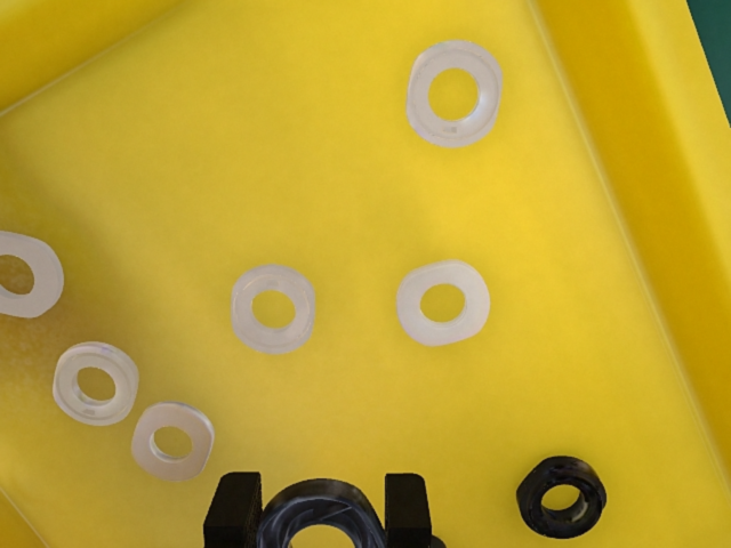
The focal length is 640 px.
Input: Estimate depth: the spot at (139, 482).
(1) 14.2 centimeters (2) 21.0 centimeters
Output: 2
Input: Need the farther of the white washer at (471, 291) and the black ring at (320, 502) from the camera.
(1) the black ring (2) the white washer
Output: 2
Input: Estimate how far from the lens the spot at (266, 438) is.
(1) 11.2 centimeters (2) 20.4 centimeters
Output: 2
